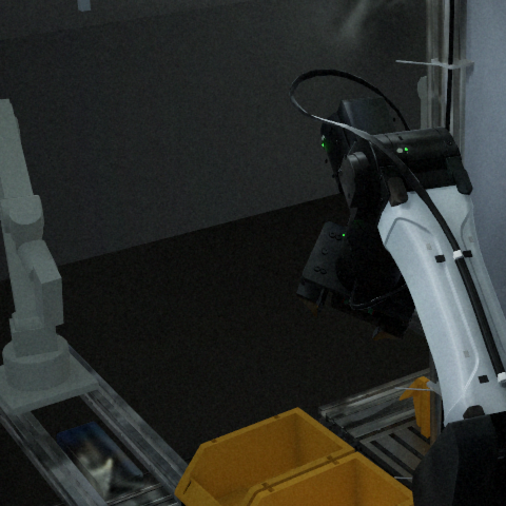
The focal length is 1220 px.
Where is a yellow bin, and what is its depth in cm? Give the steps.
Pixel: (300, 450)
Endpoints: (174, 494), (333, 433)
Span in pixels = sqrt((333 - 174)**2 + (494 - 433)**2) = 170 px
Physical span ~ 20.1 cm
Distance from the camera = focal length * physical span / span in pixels = 1220 * 20.1 / 170 = 144.2 cm
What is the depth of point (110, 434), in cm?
302.0
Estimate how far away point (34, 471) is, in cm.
287.8
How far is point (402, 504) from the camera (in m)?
1.328
